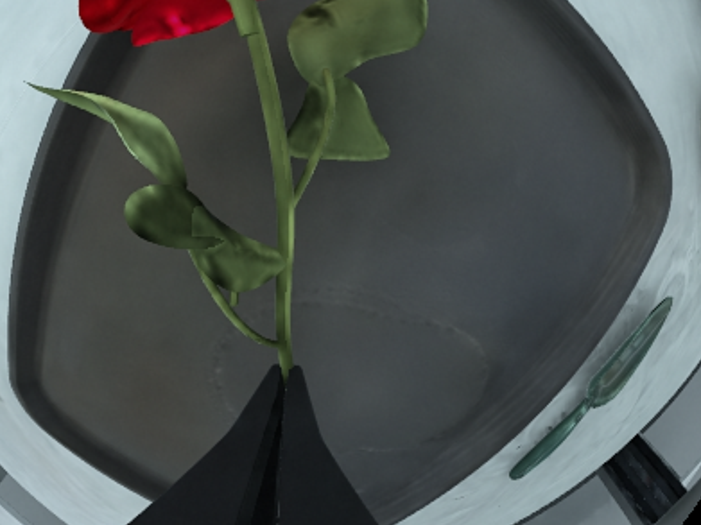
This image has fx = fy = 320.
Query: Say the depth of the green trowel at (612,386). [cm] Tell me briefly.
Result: Depth: 15.2 cm.
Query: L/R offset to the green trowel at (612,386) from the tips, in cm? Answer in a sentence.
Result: It's 23.8 cm to the right.
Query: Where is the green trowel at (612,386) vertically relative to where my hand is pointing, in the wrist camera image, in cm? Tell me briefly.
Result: Approximately 9.1 cm down.
